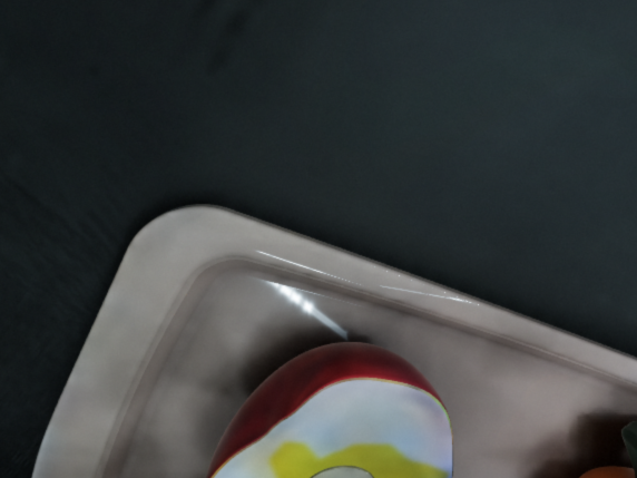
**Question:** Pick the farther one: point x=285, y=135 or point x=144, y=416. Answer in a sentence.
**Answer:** Point x=144, y=416, it's more distant.

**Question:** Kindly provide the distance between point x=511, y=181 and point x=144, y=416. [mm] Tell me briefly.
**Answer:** 108 mm or so.

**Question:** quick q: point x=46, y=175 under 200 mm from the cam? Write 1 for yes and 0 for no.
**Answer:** 1

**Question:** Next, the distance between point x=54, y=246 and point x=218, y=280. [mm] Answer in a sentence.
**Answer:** I get 40 mm.

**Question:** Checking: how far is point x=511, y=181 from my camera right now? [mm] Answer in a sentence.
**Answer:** I'd say 104 mm.

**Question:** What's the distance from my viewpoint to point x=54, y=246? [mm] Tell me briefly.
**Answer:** Around 115 mm.

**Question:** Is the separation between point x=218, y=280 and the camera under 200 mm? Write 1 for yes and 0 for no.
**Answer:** 1

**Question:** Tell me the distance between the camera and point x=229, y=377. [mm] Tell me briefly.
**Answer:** About 121 mm.

